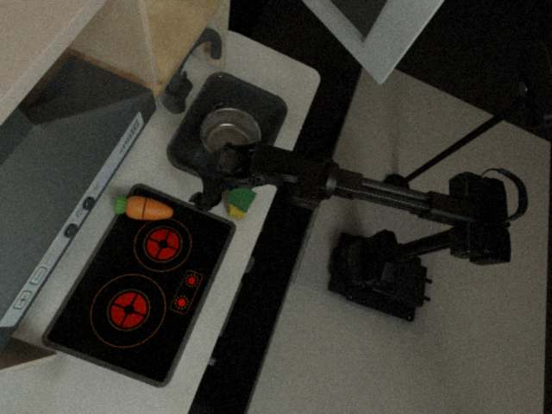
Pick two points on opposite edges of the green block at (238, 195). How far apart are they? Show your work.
Real size ≈ 3.8 cm
Endpoints: (231, 191), (251, 203)
Apparent size = sqrt((251 - 231)^2 + (203 - 191)^2) = 23 px
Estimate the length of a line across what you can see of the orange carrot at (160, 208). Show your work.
Real size ≈ 4.6 cm
Endpoints: (143, 208), (172, 208)
Apparent size = 172 - 143 = 29 px
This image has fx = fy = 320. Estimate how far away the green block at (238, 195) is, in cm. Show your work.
Distance = focal length * real size / apparent size = 320 * 3.8 / 23 = 52.9 cm
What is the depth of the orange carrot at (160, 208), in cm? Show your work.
Distance = focal length * real size / apparent size = 320 * 4.6 / 29 = 50.8 cm
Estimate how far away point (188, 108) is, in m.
0.639
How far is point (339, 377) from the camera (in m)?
0.655
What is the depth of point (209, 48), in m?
0.647
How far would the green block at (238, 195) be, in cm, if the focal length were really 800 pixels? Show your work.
Distance = focal length * real size / apparent size = 800 * 3.8 / 23 = 132.2 cm
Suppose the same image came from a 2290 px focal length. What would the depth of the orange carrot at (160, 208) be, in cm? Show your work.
Distance = focal length * real size / apparent size = 2290 * 4.6 / 29 = 363.2 cm
